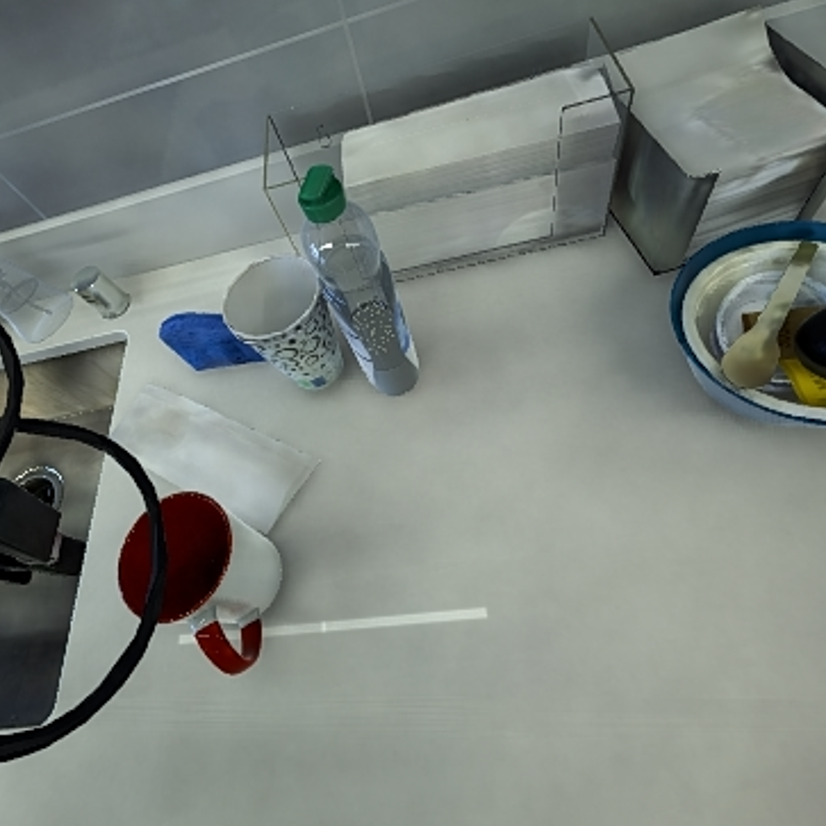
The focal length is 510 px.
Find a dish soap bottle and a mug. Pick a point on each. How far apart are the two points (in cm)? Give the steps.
Dish soap bottle: pixel (349, 246), depth ≈ 33.3 cm
Mug: pixel (219, 558), depth ≈ 44.8 cm
Difference across the image ≈ 27.2 cm
Depth difference = 44.8 - 33.3 = 11.5 cm
Straight-line distance = √(difference across the image² + depth difference²) = √(27.2² + 11.5²) = 29.5 cm
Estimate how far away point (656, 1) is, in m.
0.452
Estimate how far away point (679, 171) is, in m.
0.394
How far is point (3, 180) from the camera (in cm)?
55.9
